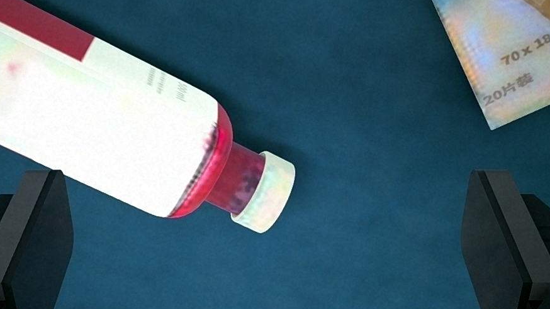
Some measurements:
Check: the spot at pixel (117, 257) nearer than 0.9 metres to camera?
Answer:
Yes
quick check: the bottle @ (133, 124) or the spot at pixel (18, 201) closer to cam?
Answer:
The spot at pixel (18, 201)
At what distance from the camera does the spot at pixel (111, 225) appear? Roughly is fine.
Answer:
About 44 centimetres
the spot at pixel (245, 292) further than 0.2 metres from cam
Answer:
Yes
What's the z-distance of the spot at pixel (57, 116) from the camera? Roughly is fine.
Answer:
About 34 centimetres
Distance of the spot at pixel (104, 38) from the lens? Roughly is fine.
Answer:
About 39 centimetres
